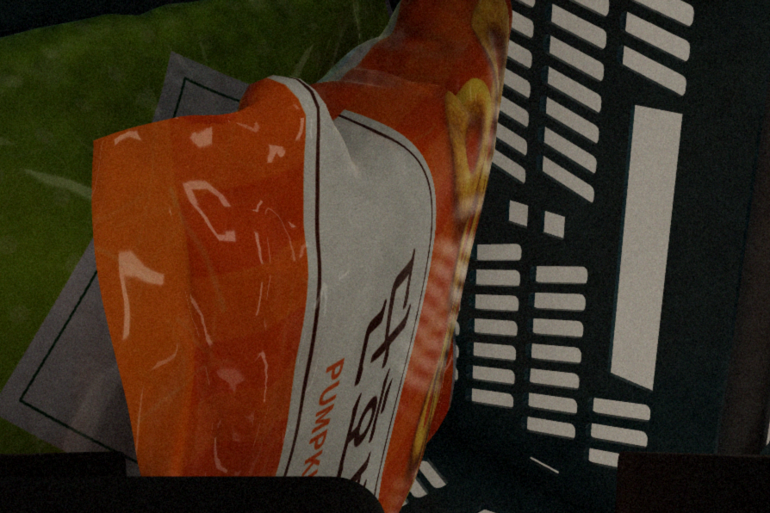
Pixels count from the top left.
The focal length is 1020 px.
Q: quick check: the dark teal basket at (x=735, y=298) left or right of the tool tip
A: right
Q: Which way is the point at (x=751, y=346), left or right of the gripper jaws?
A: right
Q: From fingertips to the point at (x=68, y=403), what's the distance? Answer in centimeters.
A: approximately 8.7 centimeters
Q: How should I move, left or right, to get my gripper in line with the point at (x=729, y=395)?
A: right
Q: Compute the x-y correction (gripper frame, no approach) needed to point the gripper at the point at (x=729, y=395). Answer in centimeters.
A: right by 9.7 centimeters, down by 1.4 centimeters
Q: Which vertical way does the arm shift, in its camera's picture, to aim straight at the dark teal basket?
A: up
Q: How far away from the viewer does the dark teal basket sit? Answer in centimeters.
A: approximately 27.1 centimeters
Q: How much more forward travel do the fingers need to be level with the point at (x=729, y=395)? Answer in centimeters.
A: approximately 9.3 centimeters
